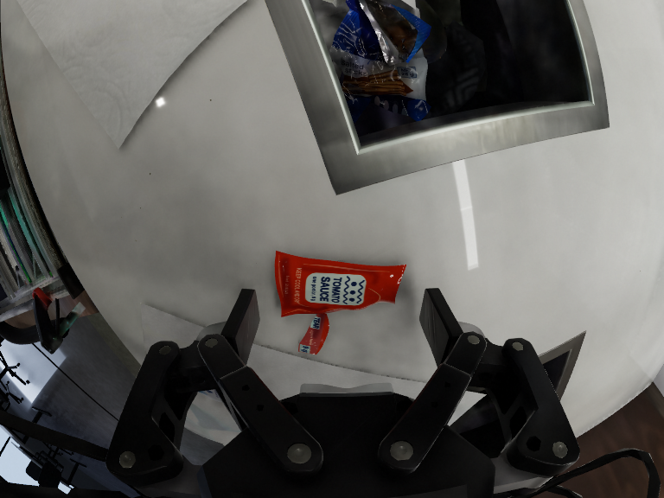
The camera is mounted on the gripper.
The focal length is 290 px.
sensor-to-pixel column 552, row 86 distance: 13.7 cm
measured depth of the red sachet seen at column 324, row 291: 15.3 cm
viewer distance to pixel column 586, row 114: 11.1 cm
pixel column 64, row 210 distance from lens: 13.6 cm
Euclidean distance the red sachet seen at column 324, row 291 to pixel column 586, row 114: 19.2 cm
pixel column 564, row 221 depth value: 14.2 cm
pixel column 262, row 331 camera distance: 17.4 cm
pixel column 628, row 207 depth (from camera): 13.6 cm
